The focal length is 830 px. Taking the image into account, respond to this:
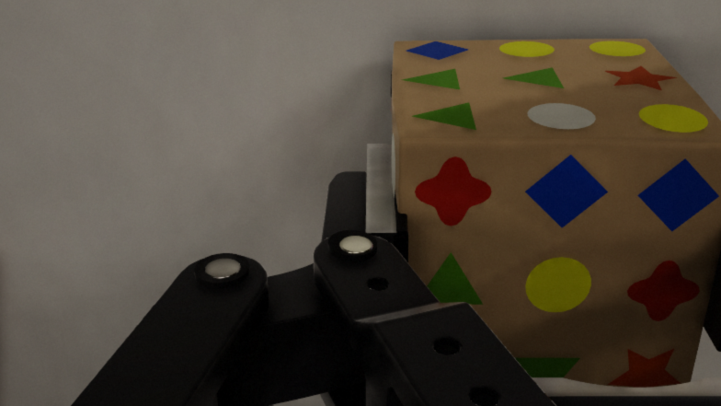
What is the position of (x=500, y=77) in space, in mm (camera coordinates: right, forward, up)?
(26, 151, 23)

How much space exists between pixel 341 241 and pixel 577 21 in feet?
0.314

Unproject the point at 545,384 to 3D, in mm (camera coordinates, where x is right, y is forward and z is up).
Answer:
(22, 97, -21)

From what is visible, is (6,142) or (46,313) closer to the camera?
(6,142)

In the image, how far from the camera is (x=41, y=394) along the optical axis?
23.7cm

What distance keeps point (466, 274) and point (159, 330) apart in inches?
2.13

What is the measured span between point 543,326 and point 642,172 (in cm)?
3.2

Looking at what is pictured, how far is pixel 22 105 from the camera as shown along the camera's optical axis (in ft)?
0.644

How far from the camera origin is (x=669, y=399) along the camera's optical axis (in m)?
0.093

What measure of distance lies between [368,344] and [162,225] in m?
0.123

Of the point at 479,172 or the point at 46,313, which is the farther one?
the point at 46,313

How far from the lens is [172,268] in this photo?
0.217 meters

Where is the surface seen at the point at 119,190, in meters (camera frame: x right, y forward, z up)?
(-0.059, 0.206, 0.003)

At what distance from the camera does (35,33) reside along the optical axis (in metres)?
0.188

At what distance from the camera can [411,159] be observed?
12.8cm

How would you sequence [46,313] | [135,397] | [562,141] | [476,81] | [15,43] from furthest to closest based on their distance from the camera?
[46,313] → [15,43] → [476,81] → [562,141] → [135,397]

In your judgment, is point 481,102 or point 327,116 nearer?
point 481,102

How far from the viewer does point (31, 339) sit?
228 mm

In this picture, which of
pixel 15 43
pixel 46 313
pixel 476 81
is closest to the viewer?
pixel 476 81

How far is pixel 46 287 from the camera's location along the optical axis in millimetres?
220

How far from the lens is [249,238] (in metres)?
0.212

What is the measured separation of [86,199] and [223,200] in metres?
0.033

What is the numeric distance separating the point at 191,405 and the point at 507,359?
36 millimetres
